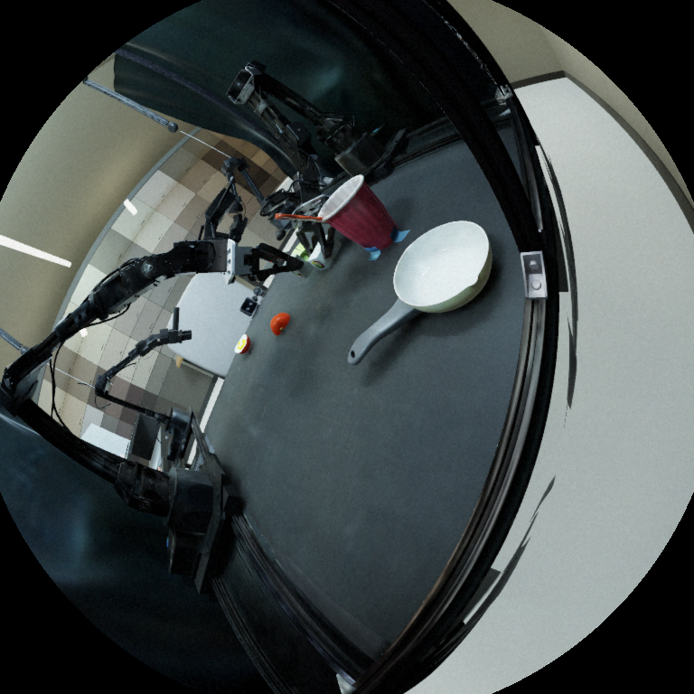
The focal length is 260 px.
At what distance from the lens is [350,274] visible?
44.6cm

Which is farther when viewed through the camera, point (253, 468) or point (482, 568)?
point (253, 468)

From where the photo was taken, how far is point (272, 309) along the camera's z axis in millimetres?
659

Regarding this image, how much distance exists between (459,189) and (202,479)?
676 millimetres

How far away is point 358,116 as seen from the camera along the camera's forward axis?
599 millimetres

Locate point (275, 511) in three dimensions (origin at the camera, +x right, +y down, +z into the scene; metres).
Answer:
(-0.102, 0.235, 0.308)

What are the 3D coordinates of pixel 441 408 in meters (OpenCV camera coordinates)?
(0.086, 0.056, 0.220)

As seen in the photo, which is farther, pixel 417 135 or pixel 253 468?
pixel 417 135

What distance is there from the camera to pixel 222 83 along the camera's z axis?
1.608 ft

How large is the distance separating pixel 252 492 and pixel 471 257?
470mm

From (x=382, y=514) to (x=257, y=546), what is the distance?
235 millimetres

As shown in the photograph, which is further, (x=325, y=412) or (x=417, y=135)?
(x=417, y=135)

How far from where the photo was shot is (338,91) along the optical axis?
0.544 metres

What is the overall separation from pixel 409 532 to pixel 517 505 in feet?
0.310

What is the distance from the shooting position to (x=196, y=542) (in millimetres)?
345

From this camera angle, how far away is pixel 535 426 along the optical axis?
0.503 feet

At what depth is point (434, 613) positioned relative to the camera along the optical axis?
110 mm
